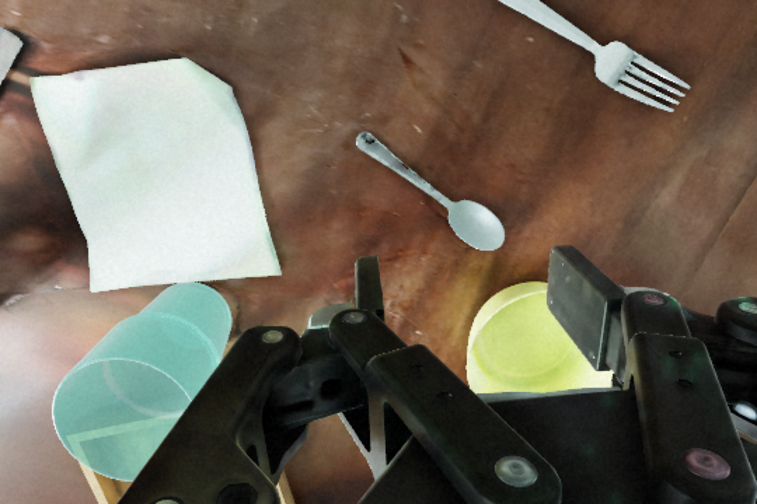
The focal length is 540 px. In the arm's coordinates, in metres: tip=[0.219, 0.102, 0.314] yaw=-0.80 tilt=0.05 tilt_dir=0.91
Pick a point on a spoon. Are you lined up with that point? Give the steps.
Spoon: at (460, 217)
Going straight down, the gripper lands at: (397, 156)
Offset right in the image ~ 0.047 m
Offset up in the image ~ -0.050 m
Image right, in the arm's axes = (cos(yaw), sin(yaw)) = (cos(-0.80), sin(-0.80)) = (0.697, -0.717)
Image up, in the arm's axes = (-sin(yaw), cos(yaw)) = (0.717, 0.697)
Move = offset right * image right + offset up * image up = 0.047 * (0.697, -0.717) + (-0.050) * (0.717, 0.697) = (-0.003, -0.069) m
New position = tip + move = (0.219, 0.102) + (-0.003, -0.069) = (0.216, 0.033) m
Distance to move = sqrt((-0.003)**2 + (-0.069)**2) = 0.069 m
Lined up (within 0.02 m)? 0.069 >= 0.02, so no
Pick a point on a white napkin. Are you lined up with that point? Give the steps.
White napkin: at (145, 221)
Going straight down, the gripper lands at: (397, 156)
Offset right in the image ~ -0.196 m
Offset up in the image ~ -0.038 m
Image right, in the arm's axes = (cos(yaw), sin(yaw)) = (cos(-0.80), sin(-0.80)) = (0.697, -0.717)
Image up, in the arm's axes = (-sin(yaw), cos(yaw)) = (0.717, 0.697)
Move = offset right * image right + offset up * image up = -0.196 * (0.697, -0.717) + (-0.038) * (0.717, 0.697) = (-0.164, 0.114) m
New position = tip + move = (0.219, 0.102) + (-0.164, 0.114) = (0.055, 0.216) m
Distance to move = sqrt((-0.164)**2 + 0.114**2) = 0.200 m
Lined up (within 0.02 m)? 0.200 >= 0.02, so no
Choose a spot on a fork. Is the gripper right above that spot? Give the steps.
Fork: at (618, 55)
Going straight down, the gripper lands at: (397, 156)
Offset right in the image ~ 0.156 m
Offset up in the image ~ 0.062 m
Image right, in the arm's axes = (cos(yaw), sin(yaw)) = (cos(-0.80), sin(-0.80)) = (0.697, -0.717)
Image up, in the arm's axes = (-sin(yaw), cos(yaw)) = (0.717, 0.697)
Move = offset right * image right + offset up * image up = 0.156 * (0.697, -0.717) + 0.062 * (0.717, 0.697) = (0.153, -0.069) m
New position = tip + move = (0.219, 0.102) + (0.153, -0.069) = (0.372, 0.033) m
Distance to move = sqrt(0.153**2 + (-0.069)**2) = 0.168 m
Lined up (within 0.02 m)? 0.168 >= 0.02, so no
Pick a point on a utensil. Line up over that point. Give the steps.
Utensil: at (9, 48)
Going straight down, the gripper lands at: (397, 156)
Offset right in the image ~ -0.267 m
Offset up in the image ~ 0.092 m
Image right, in the arm's axes = (cos(yaw), sin(yaw)) = (cos(-0.80), sin(-0.80)) = (0.697, -0.717)
Image up, in the arm's axes = (-sin(yaw), cos(yaw)) = (0.717, 0.697)
Move = offset right * image right + offset up * image up = -0.267 * (0.697, -0.717) + 0.092 * (0.717, 0.697) = (-0.120, 0.256) m
New position = tip + move = (0.219, 0.102) + (-0.120, 0.256) = (0.099, 0.358) m
Distance to move = sqrt((-0.120)**2 + 0.256**2) = 0.283 m
Lined up to begin with (within 0.02 m)? 0.283 >= 0.02, so no
